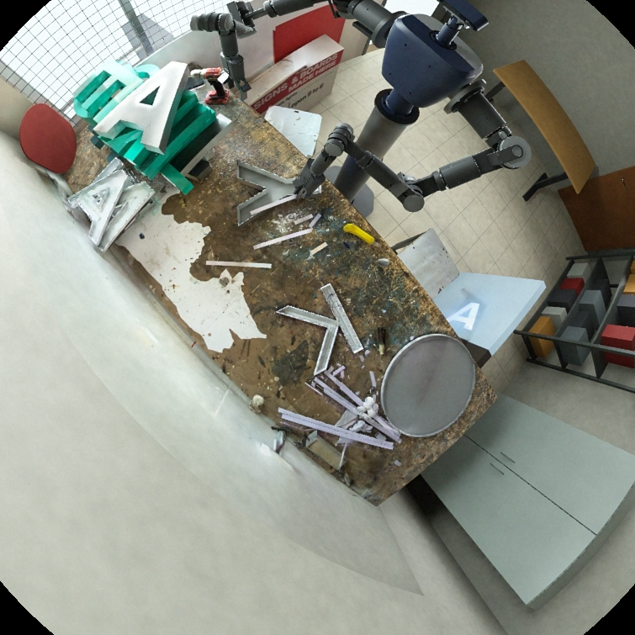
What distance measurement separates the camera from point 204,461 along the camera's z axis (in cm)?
61.5

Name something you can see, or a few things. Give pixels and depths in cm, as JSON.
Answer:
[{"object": "round grey disc", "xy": [430, 402], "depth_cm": 124.5}, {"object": "white letter", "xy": [161, 82], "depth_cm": 61.5}, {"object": "cordless drill", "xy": [221, 93], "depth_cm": 95.1}]

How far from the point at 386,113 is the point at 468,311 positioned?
4.590 ft

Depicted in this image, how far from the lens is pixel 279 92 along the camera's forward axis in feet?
4.830

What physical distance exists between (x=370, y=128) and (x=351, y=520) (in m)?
1.615

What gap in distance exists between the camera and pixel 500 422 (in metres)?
1.661

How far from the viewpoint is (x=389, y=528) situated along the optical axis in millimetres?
1132

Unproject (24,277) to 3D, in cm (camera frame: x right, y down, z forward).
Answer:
(-70.5, -9.4, 42.3)

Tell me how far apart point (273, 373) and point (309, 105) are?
2152mm

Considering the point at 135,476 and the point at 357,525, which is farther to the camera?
the point at 357,525

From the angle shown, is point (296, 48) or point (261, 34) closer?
point (261, 34)

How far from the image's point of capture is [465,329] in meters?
1.660

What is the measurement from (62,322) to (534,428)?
232.0 centimetres

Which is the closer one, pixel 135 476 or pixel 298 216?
pixel 135 476

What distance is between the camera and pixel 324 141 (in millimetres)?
2028

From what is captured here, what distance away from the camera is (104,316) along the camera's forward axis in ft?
2.235

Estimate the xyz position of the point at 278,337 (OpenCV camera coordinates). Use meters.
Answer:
(-0.156, 0.081, 1.141)

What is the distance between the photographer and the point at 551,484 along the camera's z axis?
0.990 meters
